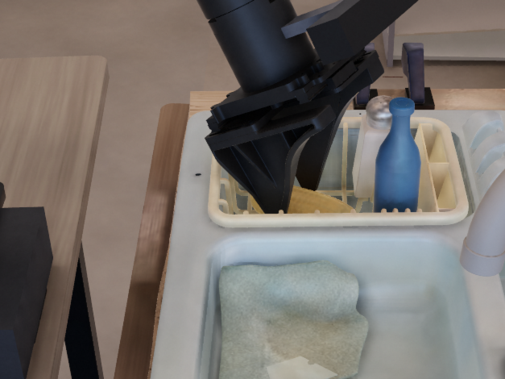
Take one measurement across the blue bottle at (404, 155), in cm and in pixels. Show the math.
Real span ≈ 3.0 cm
Endpoints: (377, 154), (420, 156)
Span in pixels = √((420 - 377)² + (156 - 154)²) = 43 px
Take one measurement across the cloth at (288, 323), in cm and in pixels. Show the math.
Real span ≈ 10.0 cm
Endpoints: (221, 323), (368, 323)
Span in pixels = 368 - 221 = 147 px
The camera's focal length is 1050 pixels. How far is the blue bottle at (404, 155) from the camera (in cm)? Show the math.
Distance from the camera = focal length · real span / span in pixels = 1050 · 3.0 / 43 = 73.3 cm
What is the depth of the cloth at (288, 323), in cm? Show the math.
Distance from the camera = focal length · real span / span in pixels = 1050 · 10.0 / 147 = 71.4 cm
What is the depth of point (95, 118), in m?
1.054
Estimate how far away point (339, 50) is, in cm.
64.0
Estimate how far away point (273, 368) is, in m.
0.690
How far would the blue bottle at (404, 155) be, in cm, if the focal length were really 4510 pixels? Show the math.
Distance from the camera = focal length · real span / span in pixels = 4510 · 3.0 / 43 = 314.7 cm
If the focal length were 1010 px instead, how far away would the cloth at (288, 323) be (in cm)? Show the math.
Distance from the camera = focal length · real span / span in pixels = 1010 · 10.0 / 147 = 68.7 cm
